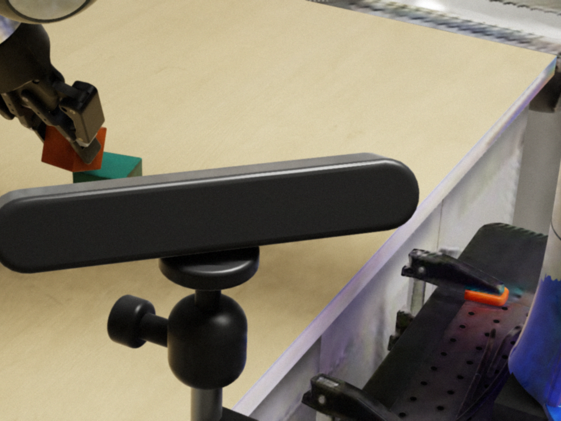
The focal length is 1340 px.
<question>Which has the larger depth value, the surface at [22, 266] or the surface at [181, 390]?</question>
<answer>the surface at [181, 390]</answer>
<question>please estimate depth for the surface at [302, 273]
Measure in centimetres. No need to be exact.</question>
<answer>119 cm</answer>
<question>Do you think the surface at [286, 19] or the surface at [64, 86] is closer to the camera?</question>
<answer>the surface at [64, 86]</answer>
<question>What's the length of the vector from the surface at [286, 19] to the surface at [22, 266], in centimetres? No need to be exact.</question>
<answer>125 cm</answer>
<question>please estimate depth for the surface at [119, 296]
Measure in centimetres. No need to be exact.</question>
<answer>115 cm</answer>
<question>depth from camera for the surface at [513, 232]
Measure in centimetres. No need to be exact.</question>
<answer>144 cm</answer>
